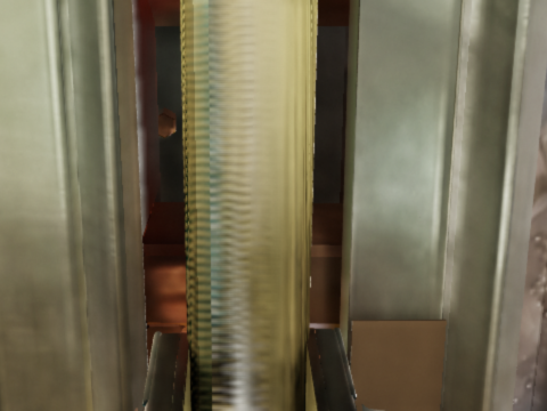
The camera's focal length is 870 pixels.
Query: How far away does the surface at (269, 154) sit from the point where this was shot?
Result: 0.138 meters
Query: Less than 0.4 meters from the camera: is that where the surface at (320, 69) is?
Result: no
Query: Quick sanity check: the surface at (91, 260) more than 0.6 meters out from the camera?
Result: no
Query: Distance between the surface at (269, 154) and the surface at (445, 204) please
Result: 0.285 meters
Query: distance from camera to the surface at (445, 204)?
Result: 0.411 meters
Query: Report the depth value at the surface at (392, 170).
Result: 0.406 meters
